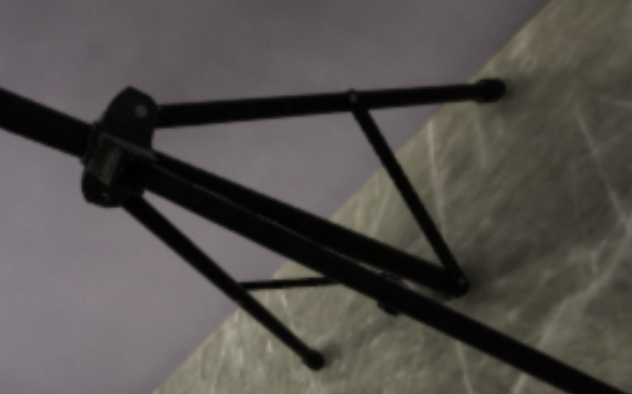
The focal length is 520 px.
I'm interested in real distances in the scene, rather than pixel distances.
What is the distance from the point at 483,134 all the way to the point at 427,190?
0.06 metres

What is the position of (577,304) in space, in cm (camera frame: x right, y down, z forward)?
(15.4, 7.2, 36.0)

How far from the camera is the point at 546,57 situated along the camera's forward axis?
18.09 inches

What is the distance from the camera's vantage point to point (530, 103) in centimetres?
45.3

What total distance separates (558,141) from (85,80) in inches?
14.16

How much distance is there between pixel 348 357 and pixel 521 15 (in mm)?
312

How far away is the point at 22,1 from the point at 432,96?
30.8 centimetres

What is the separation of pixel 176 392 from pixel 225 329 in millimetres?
153

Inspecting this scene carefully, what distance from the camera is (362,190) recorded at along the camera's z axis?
1.858 feet

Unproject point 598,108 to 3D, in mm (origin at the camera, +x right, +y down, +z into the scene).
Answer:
(174, -51, 410)

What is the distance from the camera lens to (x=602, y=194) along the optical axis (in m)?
0.38

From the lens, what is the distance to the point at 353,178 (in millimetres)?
564

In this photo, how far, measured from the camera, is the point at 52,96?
421mm

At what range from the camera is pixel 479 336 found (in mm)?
271

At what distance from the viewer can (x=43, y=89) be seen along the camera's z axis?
0.41 metres

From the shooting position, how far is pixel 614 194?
37.5cm

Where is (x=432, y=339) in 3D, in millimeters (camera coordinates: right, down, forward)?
(86, 116, 427)
